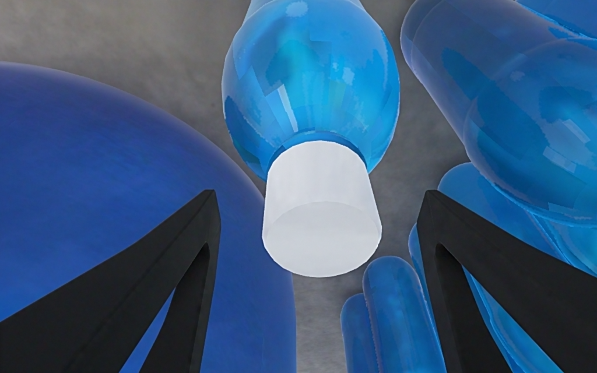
Prompt: How far away is the spot at (394, 120) from the hand's fingertips?
(1) 0.027 m (2) 0.050 m (3) 0.014 m
Response: (2)

Prompt: What forward advance puts the fingertips level with the spot at (40, 104)?
(1) 0.078 m (2) 0.144 m
Response: (2)

Prompt: Would moving the gripper 0.01 m in its pointing direction leave it still before the spot at (586, 171)?
(1) Yes (2) No
Response: (1)

Prompt: left/right distance from the fingertips to the spot at (40, 104)
(1) 0.178 m to the right (2) 0.178 m to the left
Response: (2)

Prompt: Should the hand be moved left or right to match up with the spot at (586, 171)?
(1) left (2) right
Response: (2)

